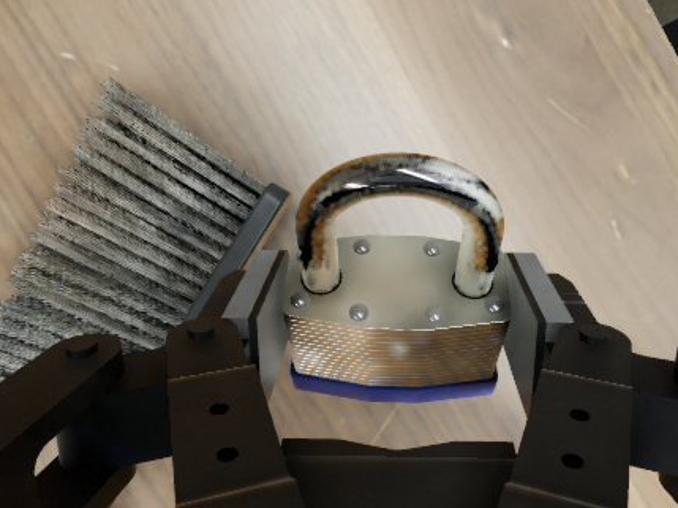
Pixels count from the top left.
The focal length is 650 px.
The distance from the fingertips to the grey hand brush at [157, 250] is 0.12 m.
